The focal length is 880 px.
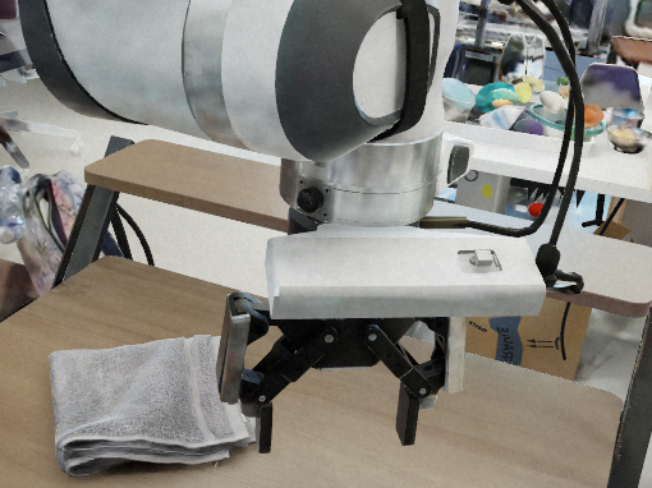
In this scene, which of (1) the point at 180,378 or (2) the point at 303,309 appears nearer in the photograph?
(2) the point at 303,309

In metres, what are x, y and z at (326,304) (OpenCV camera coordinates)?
(0.000, 0.028, 0.411)

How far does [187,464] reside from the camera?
2.440 ft

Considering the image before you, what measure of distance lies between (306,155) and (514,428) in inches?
21.57

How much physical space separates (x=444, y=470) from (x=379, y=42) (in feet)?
1.67

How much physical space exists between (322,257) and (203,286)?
25.24 inches

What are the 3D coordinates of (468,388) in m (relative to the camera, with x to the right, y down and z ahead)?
(0.144, 0.147, 0.892)

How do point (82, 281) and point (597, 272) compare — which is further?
point (82, 281)

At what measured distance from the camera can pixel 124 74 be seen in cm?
38.0

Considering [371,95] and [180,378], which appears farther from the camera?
[180,378]

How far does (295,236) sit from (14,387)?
51.2 cm

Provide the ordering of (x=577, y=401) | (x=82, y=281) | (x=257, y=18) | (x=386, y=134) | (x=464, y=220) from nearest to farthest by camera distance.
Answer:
(x=257, y=18) → (x=386, y=134) → (x=464, y=220) → (x=577, y=401) → (x=82, y=281)

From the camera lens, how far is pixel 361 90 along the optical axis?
0.36m

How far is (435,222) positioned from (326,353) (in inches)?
3.97

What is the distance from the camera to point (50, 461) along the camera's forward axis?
74.0 cm

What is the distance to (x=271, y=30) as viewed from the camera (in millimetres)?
336

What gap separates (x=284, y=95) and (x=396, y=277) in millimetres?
116

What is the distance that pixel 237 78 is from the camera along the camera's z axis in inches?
13.69

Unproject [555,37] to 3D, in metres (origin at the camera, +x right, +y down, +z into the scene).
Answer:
(0.100, -0.090, 0.388)

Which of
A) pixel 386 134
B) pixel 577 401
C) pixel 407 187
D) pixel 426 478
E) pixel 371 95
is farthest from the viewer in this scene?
pixel 577 401

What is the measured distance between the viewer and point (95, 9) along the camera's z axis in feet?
1.23

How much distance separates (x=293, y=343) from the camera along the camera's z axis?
1.710 feet

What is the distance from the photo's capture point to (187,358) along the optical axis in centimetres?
86.1
